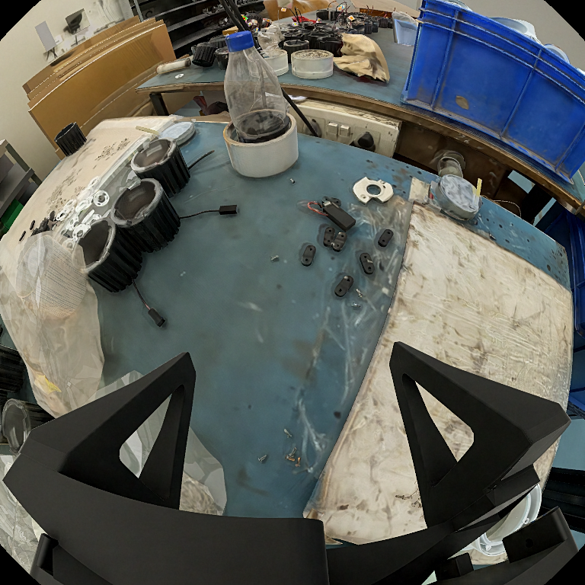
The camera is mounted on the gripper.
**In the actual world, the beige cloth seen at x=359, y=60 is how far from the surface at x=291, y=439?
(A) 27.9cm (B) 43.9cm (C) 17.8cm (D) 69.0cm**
(D) 69.0cm

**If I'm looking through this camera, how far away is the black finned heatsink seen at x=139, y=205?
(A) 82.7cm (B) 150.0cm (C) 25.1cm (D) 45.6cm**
(C) 25.1cm

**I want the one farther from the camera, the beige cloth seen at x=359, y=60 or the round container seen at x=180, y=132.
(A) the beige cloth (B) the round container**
(A) the beige cloth

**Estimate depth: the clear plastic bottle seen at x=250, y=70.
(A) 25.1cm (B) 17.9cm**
(B) 17.9cm

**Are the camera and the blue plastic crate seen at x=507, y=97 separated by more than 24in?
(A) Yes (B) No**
(B) No

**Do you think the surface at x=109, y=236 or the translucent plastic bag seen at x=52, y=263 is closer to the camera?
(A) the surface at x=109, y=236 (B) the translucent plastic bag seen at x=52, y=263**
(B) the translucent plastic bag seen at x=52, y=263

